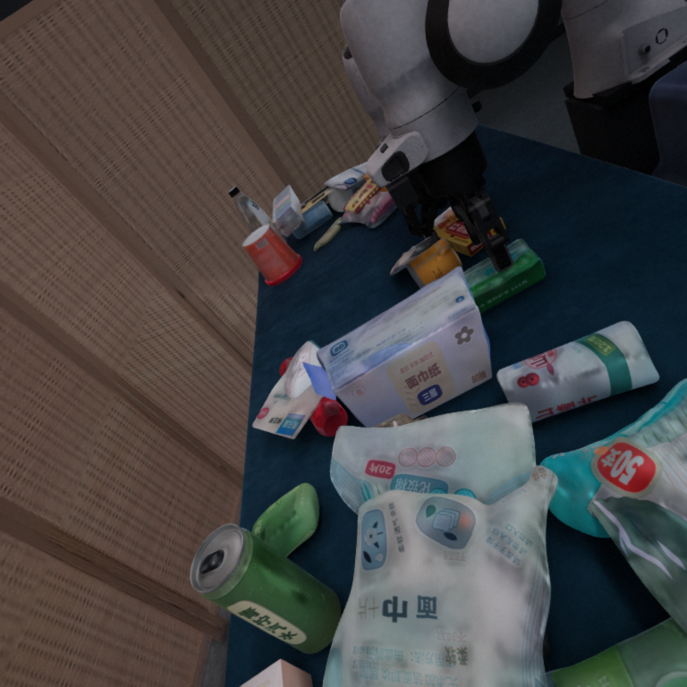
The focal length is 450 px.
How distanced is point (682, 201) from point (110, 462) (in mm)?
1461

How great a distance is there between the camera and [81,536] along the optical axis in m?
1.186

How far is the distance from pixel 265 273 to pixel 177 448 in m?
0.800

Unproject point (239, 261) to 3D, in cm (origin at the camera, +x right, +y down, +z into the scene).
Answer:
(-45.3, -35.6, 194.5)

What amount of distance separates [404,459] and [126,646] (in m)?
1.214

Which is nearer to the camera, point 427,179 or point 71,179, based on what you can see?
point 427,179

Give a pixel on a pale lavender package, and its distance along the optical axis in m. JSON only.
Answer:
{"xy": [445, 363], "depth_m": 0.494}

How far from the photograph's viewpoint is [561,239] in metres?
0.630

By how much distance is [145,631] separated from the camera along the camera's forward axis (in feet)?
4.026

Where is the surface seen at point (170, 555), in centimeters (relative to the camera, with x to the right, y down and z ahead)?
(-53.6, 65.6, 138.6)

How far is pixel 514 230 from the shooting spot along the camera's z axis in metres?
0.711

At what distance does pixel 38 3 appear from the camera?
143.2 centimetres

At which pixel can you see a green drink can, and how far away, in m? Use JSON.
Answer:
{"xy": [265, 573], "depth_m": 0.353}

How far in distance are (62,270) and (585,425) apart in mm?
1551

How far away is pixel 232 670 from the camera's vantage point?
444 millimetres

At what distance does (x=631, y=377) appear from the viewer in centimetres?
38.9

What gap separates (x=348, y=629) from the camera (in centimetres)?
31.7

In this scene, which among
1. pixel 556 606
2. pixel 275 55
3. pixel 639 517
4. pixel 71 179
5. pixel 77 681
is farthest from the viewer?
pixel 275 55

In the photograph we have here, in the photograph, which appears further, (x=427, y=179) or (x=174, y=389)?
(x=174, y=389)

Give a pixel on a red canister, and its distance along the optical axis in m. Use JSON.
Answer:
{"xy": [270, 247], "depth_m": 1.090}
